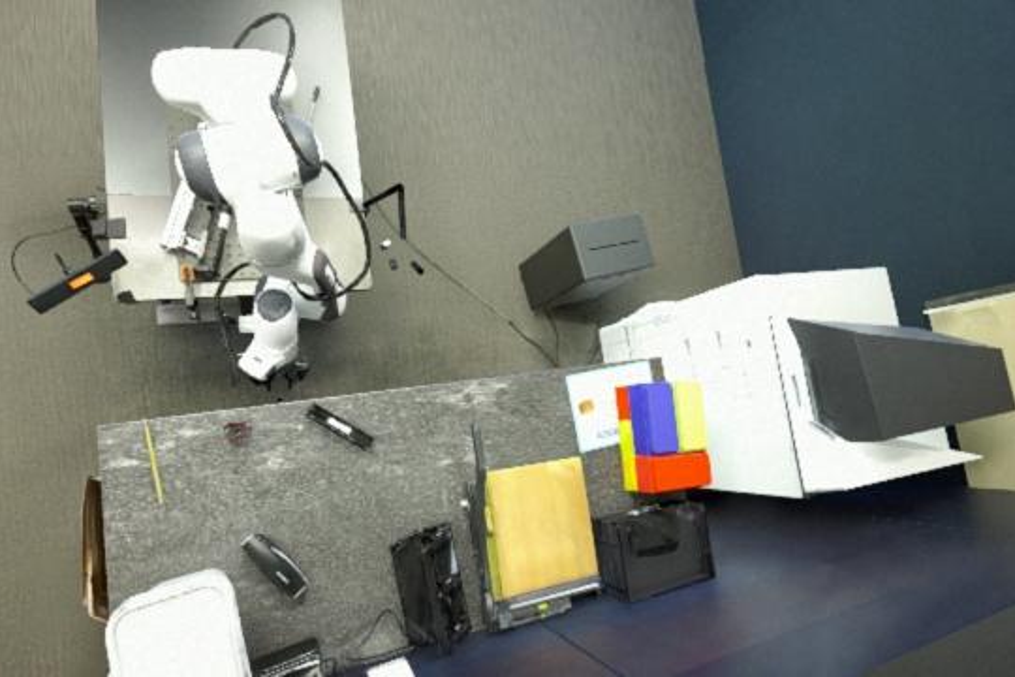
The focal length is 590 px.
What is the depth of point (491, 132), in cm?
270.1
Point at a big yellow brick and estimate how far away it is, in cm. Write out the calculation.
Pixel: (685, 416)
Edges: (684, 382), (694, 451)
Span in pixels = √((694 - 684)² + (451 - 382)²) = 70 px
True span ≈ 18.8 cm
Distance = focal length × true span / span in pixels = 590 × 18.8 / 70 = 158.5 cm
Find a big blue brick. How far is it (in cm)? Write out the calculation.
Pixel: (653, 433)
Edges: (649, 383), (657, 454)
Span in pixels = √((657 - 649)² + (454 - 383)²) = 71 px
True span ≈ 18.7 cm
Distance = focal length × true span / span in pixels = 590 × 18.7 / 71 = 155.4 cm
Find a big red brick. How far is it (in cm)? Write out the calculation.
Pixel: (658, 467)
Edges: (635, 475), (710, 468)
Span in pixels = √((710 - 635)² + (475 - 468)²) = 75 px
True span ≈ 20.6 cm
Distance = focal length × true span / span in pixels = 590 × 20.6 / 75 = 162.1 cm
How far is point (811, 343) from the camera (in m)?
1.672
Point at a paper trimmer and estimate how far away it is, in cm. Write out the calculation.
Pixel: (512, 512)
Edges: (470, 531), (588, 508)
Span in pixels = √((588 - 470)² + (531 - 508)²) = 120 px
True span ≈ 32.1 cm
Distance = focal length × true span / span in pixels = 590 × 32.1 / 120 = 157.8 cm
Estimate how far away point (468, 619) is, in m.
1.444
